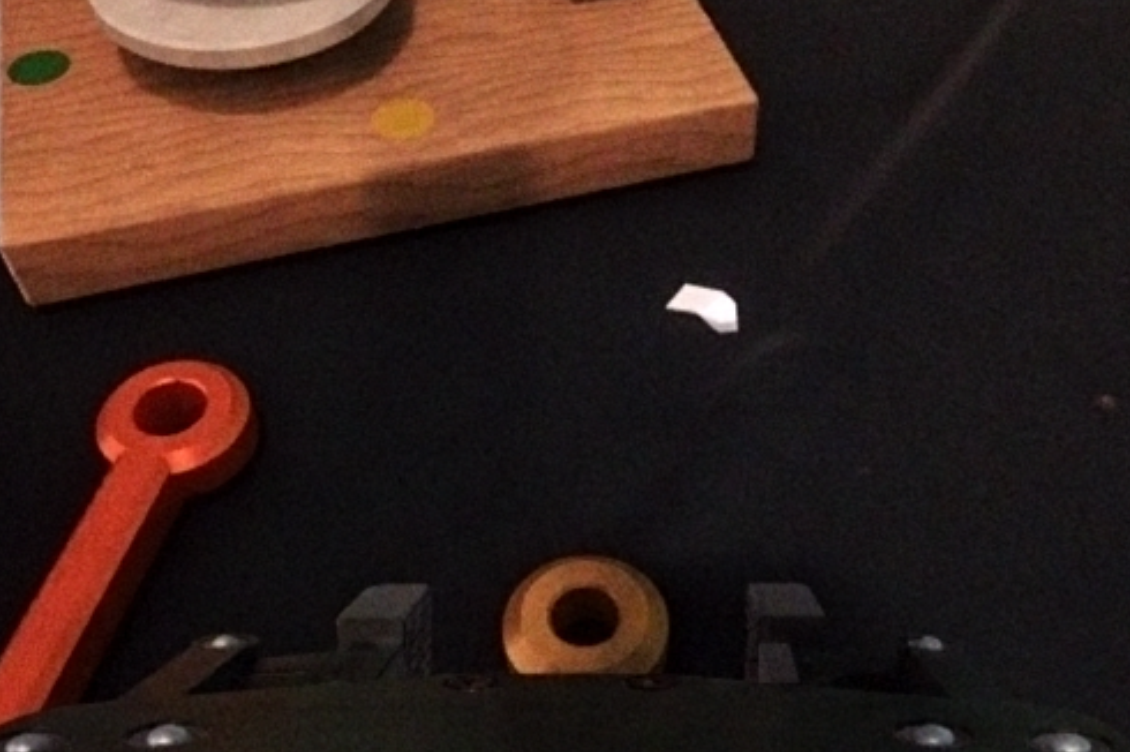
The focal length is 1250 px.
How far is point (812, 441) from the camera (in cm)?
22.2
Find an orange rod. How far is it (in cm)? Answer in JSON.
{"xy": [116, 517], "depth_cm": 20.1}
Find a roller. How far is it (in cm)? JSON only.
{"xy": [573, 582], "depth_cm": 19.2}
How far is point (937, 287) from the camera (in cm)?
24.6
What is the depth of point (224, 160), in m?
0.25
